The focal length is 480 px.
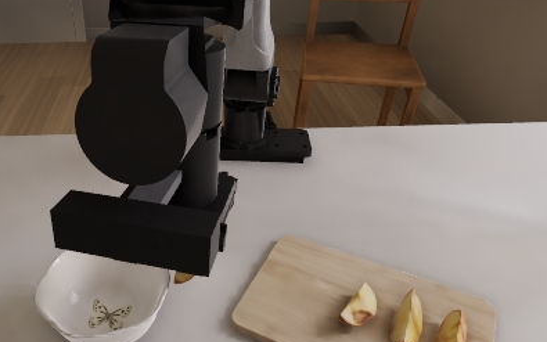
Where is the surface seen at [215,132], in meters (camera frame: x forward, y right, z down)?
(0.310, -0.039, -0.025)

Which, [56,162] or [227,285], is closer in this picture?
[227,285]

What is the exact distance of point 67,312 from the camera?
423 millimetres

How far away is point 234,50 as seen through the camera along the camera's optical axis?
0.595 m

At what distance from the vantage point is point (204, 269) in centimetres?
24.3

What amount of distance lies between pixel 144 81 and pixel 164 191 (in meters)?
0.083

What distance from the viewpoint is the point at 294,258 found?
1.761 ft

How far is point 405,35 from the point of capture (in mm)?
2091

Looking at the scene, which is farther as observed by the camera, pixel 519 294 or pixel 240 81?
pixel 240 81

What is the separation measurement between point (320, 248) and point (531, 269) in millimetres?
226

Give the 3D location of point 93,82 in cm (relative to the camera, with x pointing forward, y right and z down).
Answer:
(21.0, -8.3, -4.1)

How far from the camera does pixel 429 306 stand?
0.501 m

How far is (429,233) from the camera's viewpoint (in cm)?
61.8

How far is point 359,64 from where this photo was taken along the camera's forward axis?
1.912 m

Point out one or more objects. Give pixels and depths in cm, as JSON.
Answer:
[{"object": "apple slice", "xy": [409, 334], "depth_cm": 44.5}, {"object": "wooden cutting board", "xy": [284, 312], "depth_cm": 46.9}]

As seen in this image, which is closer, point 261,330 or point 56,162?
point 261,330

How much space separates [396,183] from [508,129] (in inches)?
11.02

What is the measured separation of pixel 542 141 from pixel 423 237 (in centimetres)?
35.3
